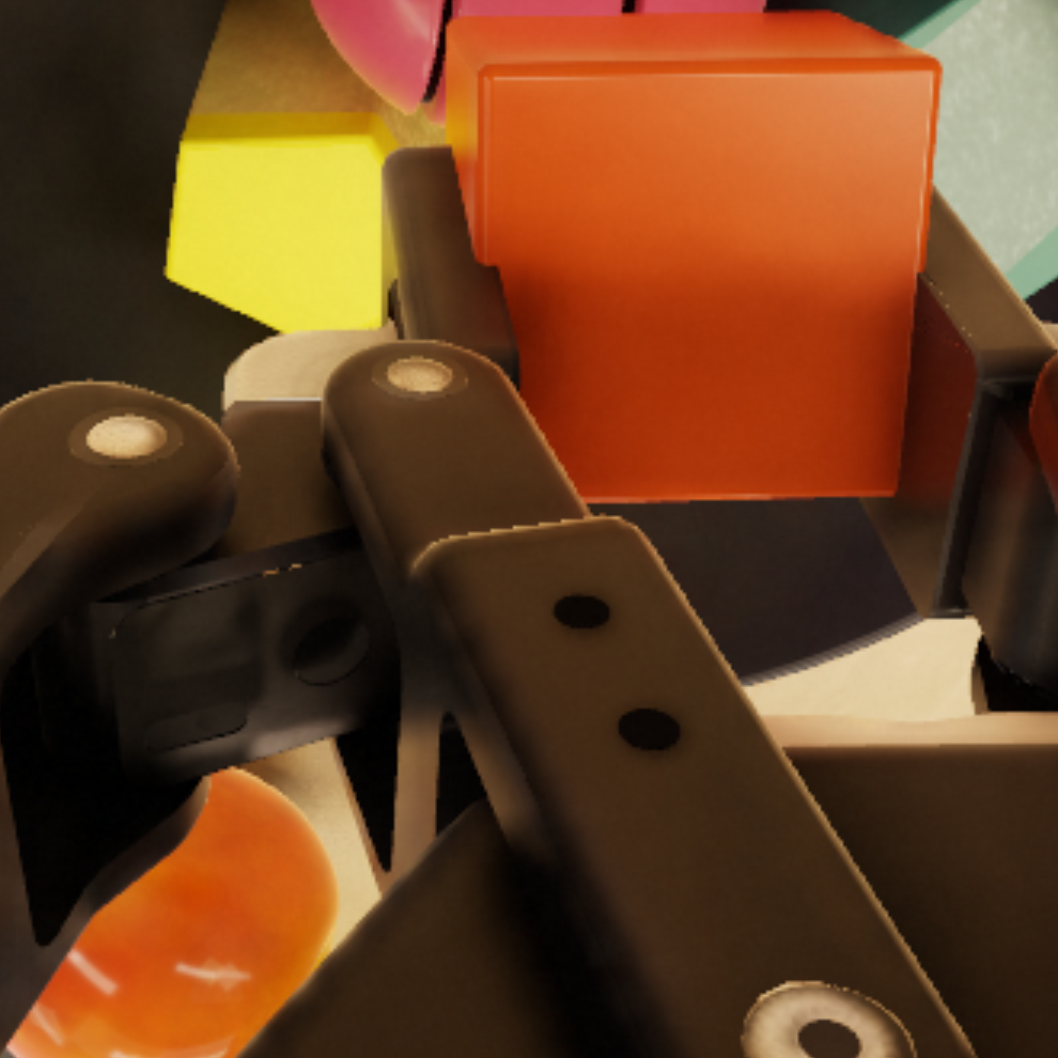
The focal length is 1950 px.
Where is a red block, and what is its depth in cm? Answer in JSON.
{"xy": [751, 242], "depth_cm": 13.9}
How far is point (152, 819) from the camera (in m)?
0.12
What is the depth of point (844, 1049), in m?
0.07
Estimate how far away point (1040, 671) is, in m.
0.13
